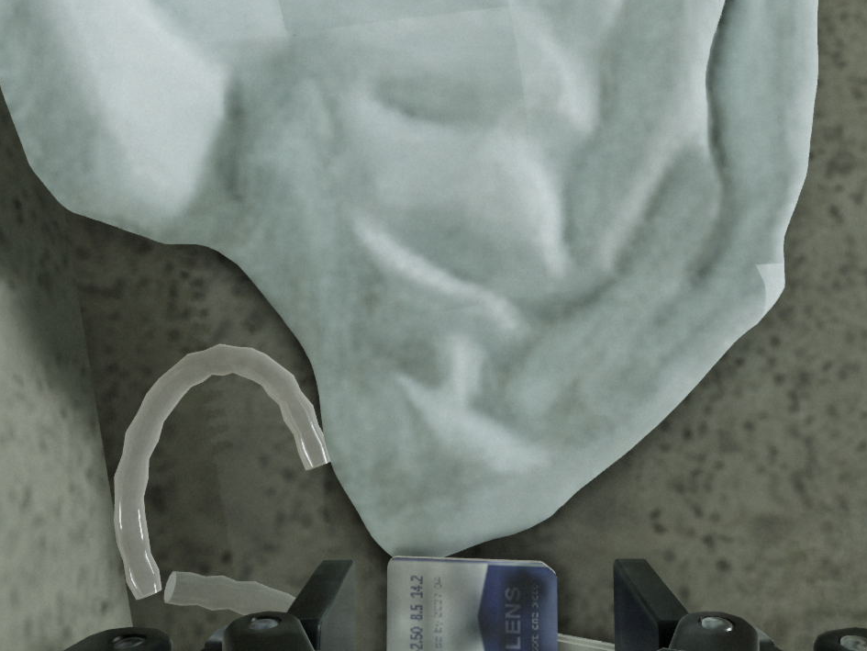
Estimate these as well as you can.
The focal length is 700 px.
the clear retainer at x=258, y=594 camera depth:
19.1 cm.
left or right from the jaws to the clear retainer at x=258, y=594:
Left.
fingers closest to point x=326, y=254 or point x=508, y=604:
Point x=508, y=604.
point x=738, y=437 from gripper fingertips:
9.3 cm.
